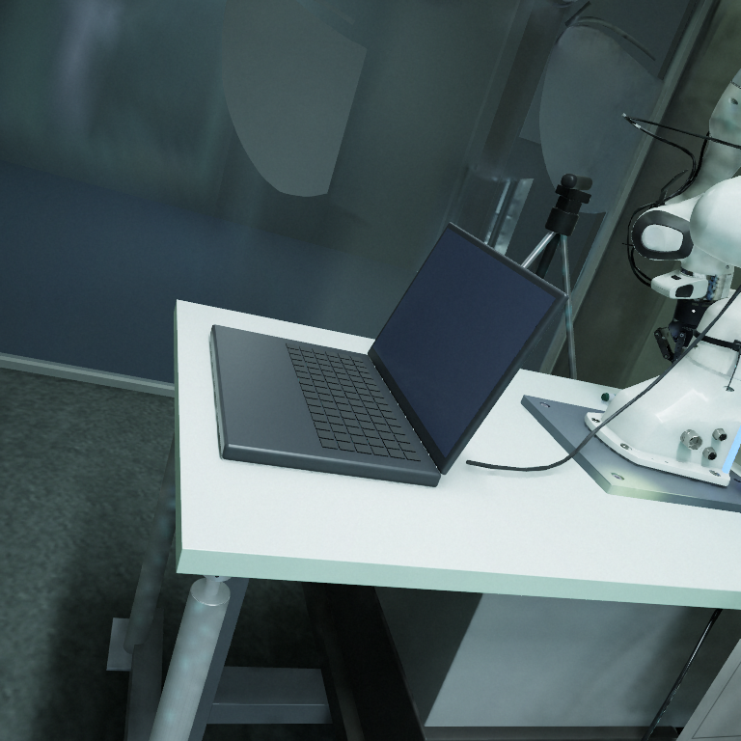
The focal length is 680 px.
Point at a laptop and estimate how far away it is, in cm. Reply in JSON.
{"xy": [422, 363], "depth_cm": 85.0}
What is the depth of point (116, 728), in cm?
115.0
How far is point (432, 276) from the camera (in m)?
0.927
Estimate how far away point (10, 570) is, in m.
1.391
